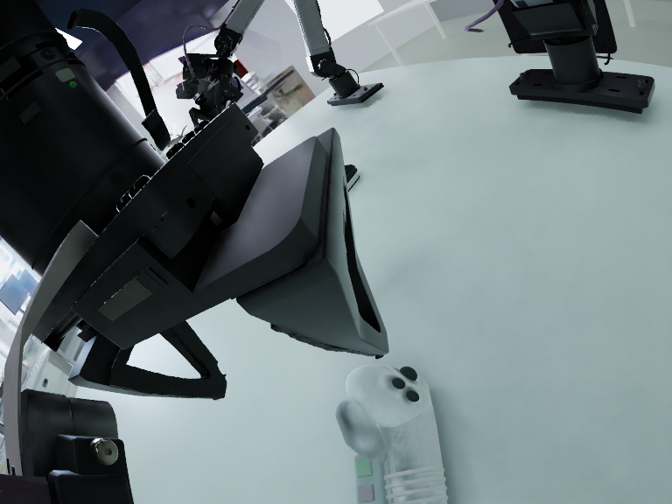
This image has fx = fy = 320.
Straight-line distance, the spot at pixel (102, 129) to the spot at pixel (586, 48)?
[A] 422 mm
[B] 222 mm
A
I'd like the distance from the camera to the spot at pixel (125, 315).
[A] 122 mm
[B] 63 mm
B
What distance is the spot at pixel (586, 48) from the camera at?
[A] 491 mm
[B] 105 mm
[C] 227 mm
C
